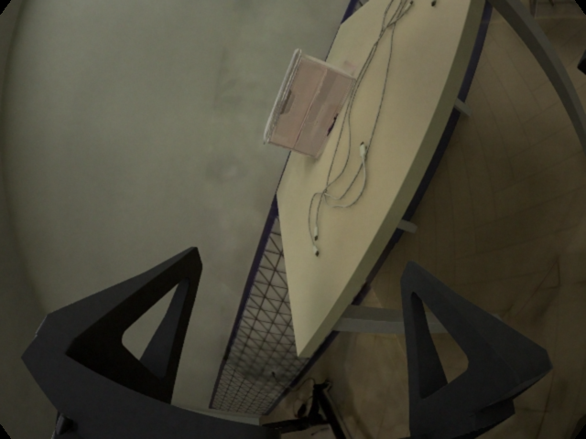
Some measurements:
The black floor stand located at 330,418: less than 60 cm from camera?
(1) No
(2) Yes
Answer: (1)
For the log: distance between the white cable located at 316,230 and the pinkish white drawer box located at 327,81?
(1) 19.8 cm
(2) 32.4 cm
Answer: (2)
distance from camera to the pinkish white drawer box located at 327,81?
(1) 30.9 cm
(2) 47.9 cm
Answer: (2)
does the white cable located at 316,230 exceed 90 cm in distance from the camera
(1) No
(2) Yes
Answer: (1)
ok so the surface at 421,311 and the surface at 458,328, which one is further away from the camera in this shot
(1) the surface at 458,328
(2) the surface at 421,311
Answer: (2)
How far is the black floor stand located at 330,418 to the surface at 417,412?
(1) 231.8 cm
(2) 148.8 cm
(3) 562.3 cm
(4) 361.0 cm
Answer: (2)
